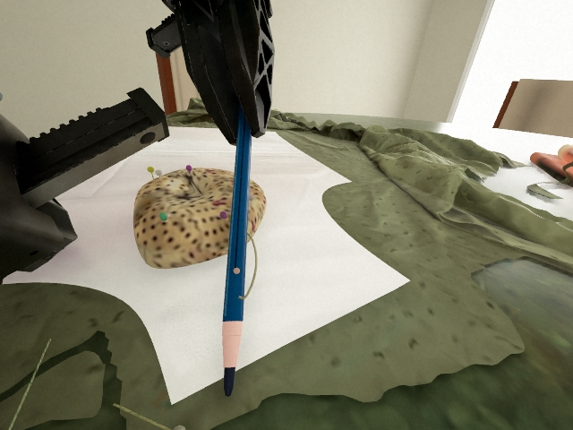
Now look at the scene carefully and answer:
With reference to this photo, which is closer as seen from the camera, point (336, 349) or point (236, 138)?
point (336, 349)

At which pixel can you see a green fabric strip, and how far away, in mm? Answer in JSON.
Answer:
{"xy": [534, 186], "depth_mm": 302}

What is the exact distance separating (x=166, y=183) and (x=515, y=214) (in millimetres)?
266

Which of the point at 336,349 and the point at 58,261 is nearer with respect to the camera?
the point at 336,349

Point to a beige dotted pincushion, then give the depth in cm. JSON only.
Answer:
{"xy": [192, 209], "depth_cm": 13.1}

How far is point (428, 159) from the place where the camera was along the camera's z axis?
0.320m

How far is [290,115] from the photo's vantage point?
701 mm

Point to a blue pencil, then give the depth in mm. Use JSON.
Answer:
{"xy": [243, 155], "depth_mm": 112}

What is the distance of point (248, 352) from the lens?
9.0 cm

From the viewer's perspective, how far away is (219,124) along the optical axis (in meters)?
0.119

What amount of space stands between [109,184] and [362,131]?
0.434m

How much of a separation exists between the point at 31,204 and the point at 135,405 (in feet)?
0.211

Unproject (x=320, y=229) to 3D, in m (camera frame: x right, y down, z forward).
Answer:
(0.023, 0.010, 0.172)

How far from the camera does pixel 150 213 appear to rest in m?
0.125

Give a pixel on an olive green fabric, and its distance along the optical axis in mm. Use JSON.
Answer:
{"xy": [419, 216], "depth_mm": 209}

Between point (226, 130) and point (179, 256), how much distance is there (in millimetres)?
64

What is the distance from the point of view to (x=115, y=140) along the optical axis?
0.073 metres

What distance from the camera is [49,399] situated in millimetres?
75

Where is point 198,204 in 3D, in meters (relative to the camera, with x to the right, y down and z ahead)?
(-0.047, -0.005, 0.135)

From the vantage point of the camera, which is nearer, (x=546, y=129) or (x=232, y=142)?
(x=232, y=142)

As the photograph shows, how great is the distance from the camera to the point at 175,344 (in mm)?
91
